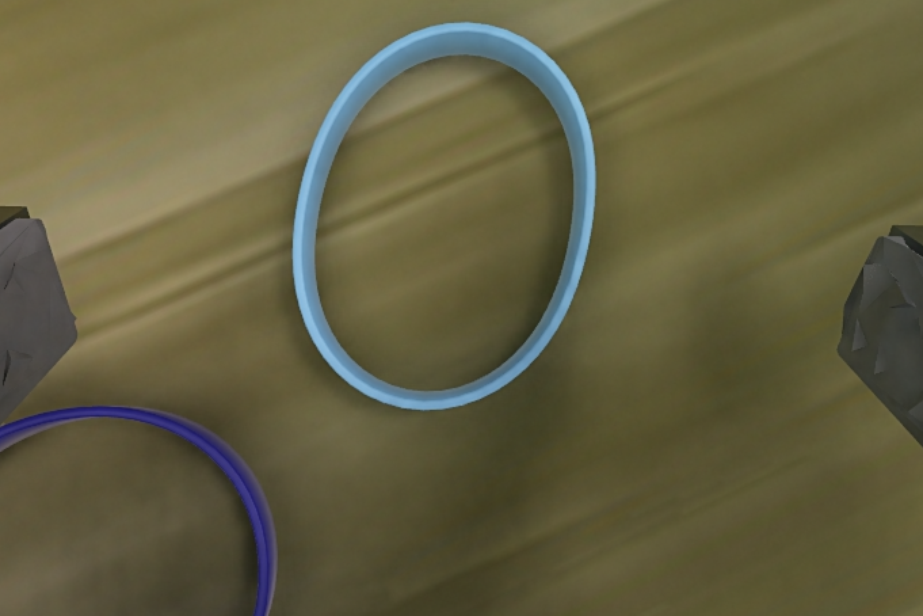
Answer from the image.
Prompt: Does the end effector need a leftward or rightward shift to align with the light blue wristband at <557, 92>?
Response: right

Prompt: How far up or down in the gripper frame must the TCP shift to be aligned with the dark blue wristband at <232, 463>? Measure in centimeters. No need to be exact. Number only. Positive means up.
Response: -5

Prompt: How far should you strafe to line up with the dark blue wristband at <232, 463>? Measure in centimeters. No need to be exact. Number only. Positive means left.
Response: 4

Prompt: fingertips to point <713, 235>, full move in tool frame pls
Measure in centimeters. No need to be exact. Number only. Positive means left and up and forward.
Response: -5, -2, 6

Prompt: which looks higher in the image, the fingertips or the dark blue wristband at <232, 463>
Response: the fingertips

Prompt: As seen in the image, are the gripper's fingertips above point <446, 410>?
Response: yes

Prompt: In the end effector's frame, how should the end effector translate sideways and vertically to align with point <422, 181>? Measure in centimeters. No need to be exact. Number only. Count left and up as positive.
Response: 1, -1

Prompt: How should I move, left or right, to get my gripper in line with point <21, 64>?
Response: left

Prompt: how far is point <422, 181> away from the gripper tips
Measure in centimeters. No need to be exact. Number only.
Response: 6

